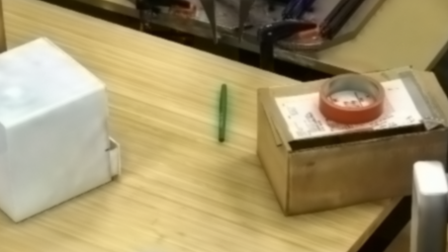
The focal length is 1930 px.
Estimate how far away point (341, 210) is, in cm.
267.0
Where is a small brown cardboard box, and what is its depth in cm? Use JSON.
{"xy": [290, 126], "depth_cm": 264.9}
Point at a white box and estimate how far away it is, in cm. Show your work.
Pixel: (16, 126)
Edges: (1, 53), (61, 203)
Size in the image = √((61 − 1)² + (203 − 53)²) = 162 px
Real size ≈ 22.6 cm
Distance from the camera = focal length × real size ÷ size in the image = 1930 × 22.6 ÷ 162 = 269.2 cm
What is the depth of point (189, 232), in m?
2.634
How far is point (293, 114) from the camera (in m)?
2.671
